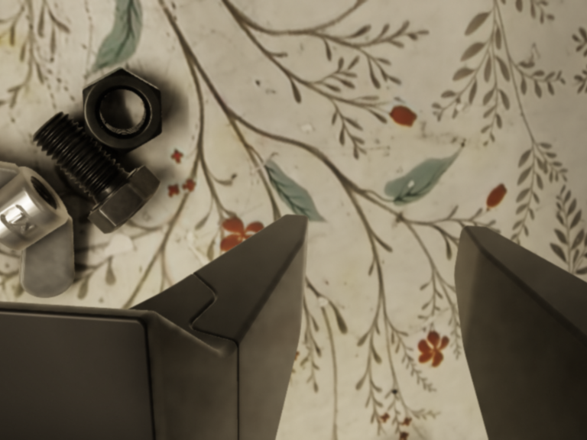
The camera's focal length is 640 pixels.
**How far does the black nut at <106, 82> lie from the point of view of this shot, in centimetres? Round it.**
18 cm

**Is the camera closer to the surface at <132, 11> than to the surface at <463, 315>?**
No

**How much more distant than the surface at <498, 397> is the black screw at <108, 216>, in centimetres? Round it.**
9 cm

